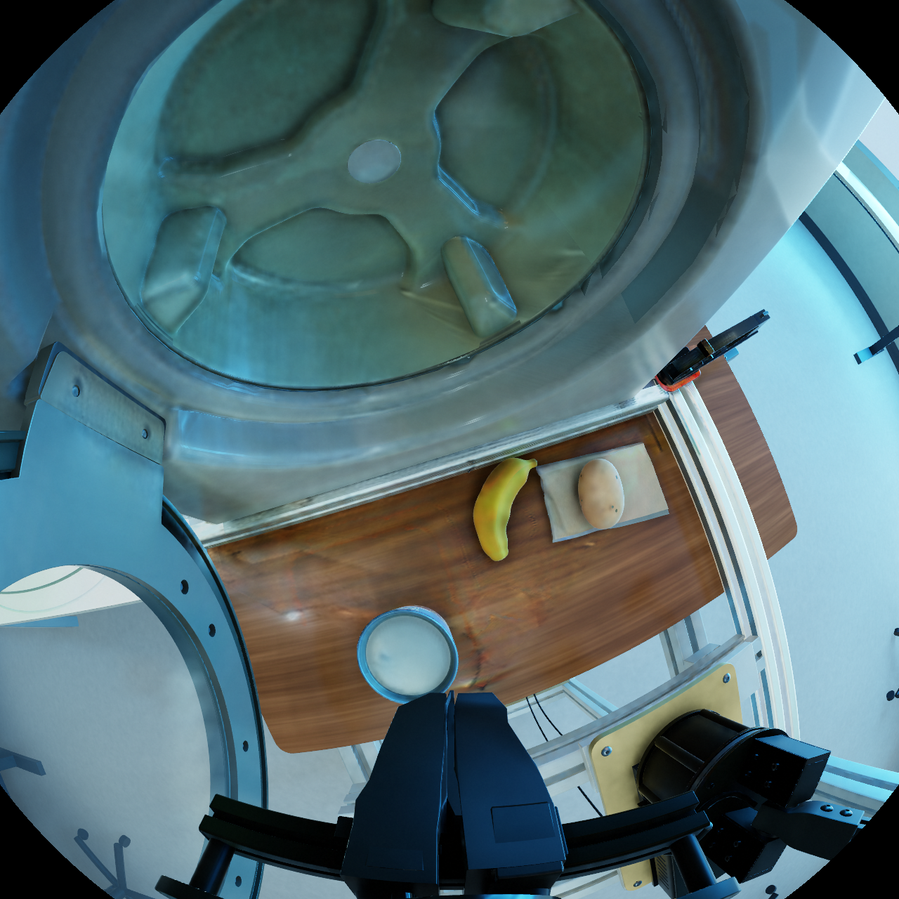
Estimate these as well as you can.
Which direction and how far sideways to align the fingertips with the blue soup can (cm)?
Left 2.5 centimeters.
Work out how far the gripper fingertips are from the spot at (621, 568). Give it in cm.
Approximately 27.5 centimeters.
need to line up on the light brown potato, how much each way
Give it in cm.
Right 12.7 centimeters; up 1.1 centimeters.
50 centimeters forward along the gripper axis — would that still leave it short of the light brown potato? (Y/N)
N.
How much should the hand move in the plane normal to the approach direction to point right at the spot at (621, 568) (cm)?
Right 15.3 centimeters; down 7.1 centimeters.
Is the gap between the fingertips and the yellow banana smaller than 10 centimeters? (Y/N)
N.
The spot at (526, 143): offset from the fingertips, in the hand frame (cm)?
Right 4.8 centimeters; up 24.1 centimeters; forward 14.0 centimeters.
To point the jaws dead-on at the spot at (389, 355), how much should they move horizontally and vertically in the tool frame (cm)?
Left 3.9 centimeters; up 10.5 centimeters.
